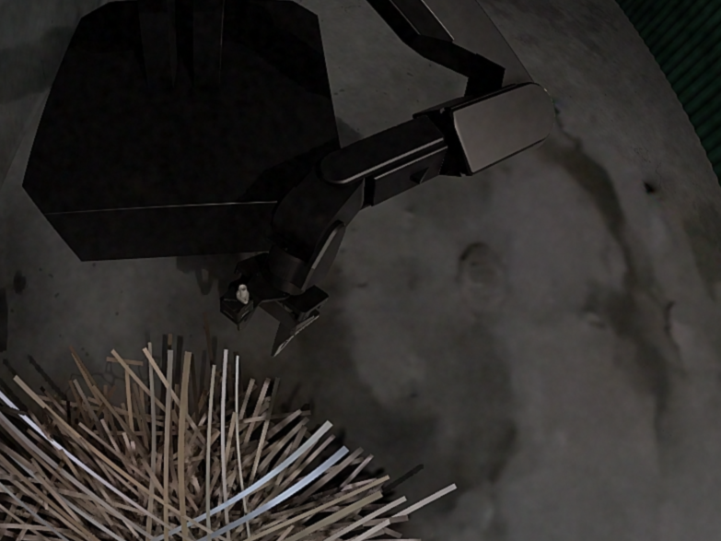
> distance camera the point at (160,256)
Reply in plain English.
0.783 m, roughly.
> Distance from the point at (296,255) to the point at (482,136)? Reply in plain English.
Estimated: 0.252 m.
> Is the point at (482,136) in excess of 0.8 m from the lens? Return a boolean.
False
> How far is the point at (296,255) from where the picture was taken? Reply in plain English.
The camera is 0.435 m from the point at (296,255).
